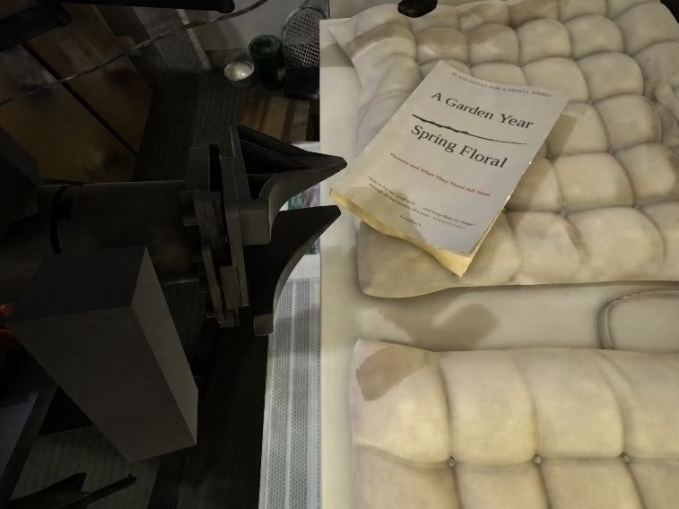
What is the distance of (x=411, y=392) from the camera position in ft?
0.775

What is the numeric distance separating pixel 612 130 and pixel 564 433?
12.22 inches

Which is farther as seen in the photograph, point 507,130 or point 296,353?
point 296,353

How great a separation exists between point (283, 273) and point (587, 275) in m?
0.282

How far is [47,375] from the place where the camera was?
0.321m

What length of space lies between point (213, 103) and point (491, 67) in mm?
1427

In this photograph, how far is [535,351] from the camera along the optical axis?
270 mm

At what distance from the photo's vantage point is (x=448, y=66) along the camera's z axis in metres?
0.346

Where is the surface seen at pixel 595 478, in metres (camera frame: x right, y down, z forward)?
(0.183, 0.161, 0.219)

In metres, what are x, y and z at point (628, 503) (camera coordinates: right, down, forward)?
(0.201, 0.173, 0.213)

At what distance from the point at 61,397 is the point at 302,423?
0.380 m

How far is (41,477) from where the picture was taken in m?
0.938

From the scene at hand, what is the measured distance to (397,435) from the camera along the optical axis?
0.748ft

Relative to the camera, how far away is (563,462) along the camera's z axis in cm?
22.9

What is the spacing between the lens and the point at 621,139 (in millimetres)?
323

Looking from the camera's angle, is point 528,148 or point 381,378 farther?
point 528,148

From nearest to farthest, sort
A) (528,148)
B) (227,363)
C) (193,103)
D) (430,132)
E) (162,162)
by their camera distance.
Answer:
(528,148) → (430,132) → (227,363) → (162,162) → (193,103)

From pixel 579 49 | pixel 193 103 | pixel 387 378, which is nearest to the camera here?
pixel 387 378

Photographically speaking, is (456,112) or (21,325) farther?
(456,112)

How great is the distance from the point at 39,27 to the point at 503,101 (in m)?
0.567

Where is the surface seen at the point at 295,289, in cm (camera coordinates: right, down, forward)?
(-7.9, 6.2, 55.1)

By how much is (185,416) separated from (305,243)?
0.124 m

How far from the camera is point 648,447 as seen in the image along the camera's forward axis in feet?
0.742
